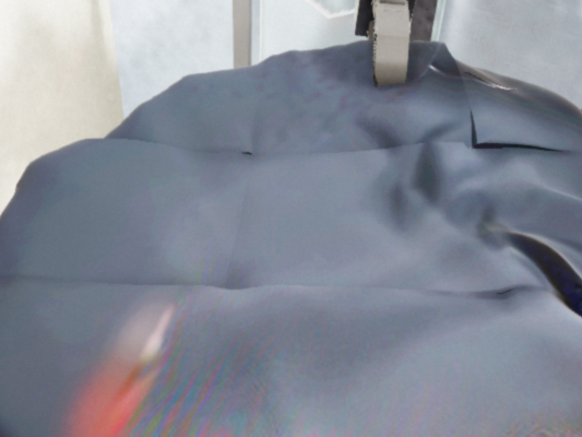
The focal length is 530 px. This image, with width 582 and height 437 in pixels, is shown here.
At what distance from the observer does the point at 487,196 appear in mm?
384

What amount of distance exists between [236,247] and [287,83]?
7.06 inches

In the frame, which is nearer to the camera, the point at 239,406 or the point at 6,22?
the point at 239,406

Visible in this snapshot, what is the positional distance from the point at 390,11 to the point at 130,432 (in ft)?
1.23

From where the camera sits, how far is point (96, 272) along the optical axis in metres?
0.33

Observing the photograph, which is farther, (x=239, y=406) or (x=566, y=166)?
(x=566, y=166)

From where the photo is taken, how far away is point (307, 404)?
0.24 meters

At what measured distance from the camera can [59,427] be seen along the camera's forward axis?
25.7 cm

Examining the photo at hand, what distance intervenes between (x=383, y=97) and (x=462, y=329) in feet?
0.74

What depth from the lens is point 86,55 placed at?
172.8cm

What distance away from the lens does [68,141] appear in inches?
66.06

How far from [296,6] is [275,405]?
1.28m

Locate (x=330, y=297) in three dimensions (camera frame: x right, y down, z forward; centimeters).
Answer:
(2.2, 4.5, 29.8)

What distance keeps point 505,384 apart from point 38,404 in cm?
22.3

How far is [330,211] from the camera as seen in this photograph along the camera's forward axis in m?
0.37

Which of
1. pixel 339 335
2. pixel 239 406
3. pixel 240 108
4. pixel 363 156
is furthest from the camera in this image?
pixel 240 108

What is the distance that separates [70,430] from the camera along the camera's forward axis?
0.840ft

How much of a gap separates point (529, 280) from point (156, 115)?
0.32 m

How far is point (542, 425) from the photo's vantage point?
219 mm

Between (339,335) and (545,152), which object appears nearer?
(339,335)

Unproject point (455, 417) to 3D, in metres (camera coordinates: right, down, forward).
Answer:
(0.074, 0.089, 0.232)

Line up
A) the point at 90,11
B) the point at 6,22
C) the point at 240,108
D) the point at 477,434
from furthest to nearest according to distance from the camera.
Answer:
1. the point at 90,11
2. the point at 6,22
3. the point at 240,108
4. the point at 477,434

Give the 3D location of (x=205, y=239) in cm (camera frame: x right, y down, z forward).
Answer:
(-5.8, 1.5, 36.2)
